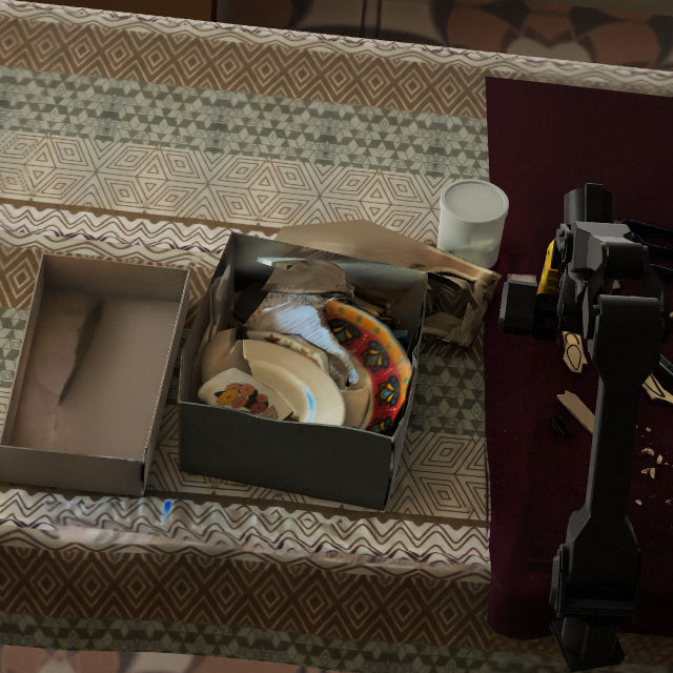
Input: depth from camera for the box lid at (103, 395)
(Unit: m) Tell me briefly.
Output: 2.99 metres from the camera.
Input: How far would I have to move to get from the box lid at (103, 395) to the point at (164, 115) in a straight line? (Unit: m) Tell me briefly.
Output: They're about 0.55 metres apart.
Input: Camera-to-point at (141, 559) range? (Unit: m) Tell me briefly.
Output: 2.85 metres from the camera.
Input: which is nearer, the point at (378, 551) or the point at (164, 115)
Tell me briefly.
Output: The point at (378, 551), by the look of it.
